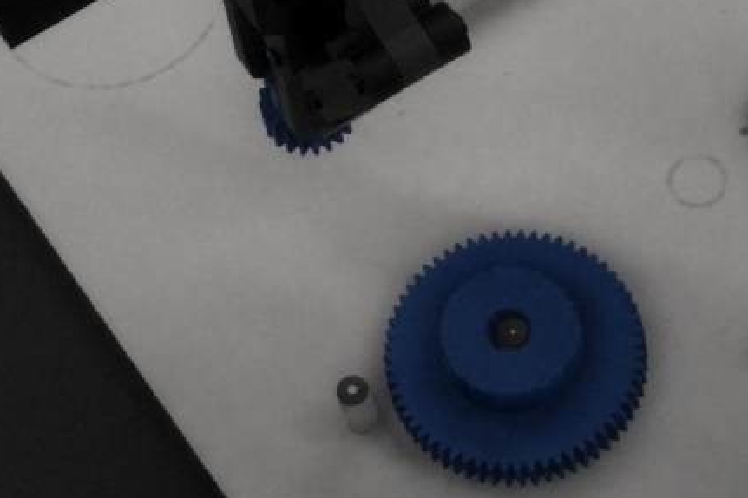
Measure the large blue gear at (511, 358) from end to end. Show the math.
True size ≈ 6.2 cm
Edge pixels: (388, 389), (643, 326)
Size in pixels = sqrt((643 - 388)^2 + (389 - 326)^2) = 263 px
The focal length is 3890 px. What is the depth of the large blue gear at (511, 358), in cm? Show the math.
Distance = focal length * true size / size in pixels = 3890 * 6.2 / 263 = 91.7 cm
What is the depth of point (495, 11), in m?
0.98
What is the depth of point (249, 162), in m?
0.97
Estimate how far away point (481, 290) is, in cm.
91.9
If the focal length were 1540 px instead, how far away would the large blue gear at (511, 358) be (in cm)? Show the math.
Distance = focal length * true size / size in pixels = 1540 * 6.2 / 263 = 36.3 cm
